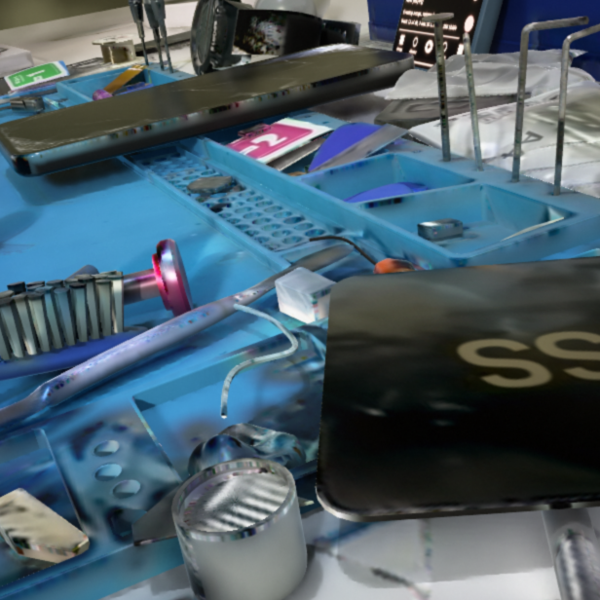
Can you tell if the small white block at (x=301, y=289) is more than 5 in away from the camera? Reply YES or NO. YES
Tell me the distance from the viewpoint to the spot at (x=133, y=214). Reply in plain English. The spot at (x=133, y=214) is at a depth of 11.2 in.
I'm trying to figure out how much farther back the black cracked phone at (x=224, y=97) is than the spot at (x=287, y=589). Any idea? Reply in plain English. From the camera, the black cracked phone at (x=224, y=97) is more distant than the spot at (x=287, y=589) by 8.5 in.
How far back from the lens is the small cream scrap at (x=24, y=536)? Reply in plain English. The camera sees the small cream scrap at (x=24, y=536) at a depth of 5.2 in.
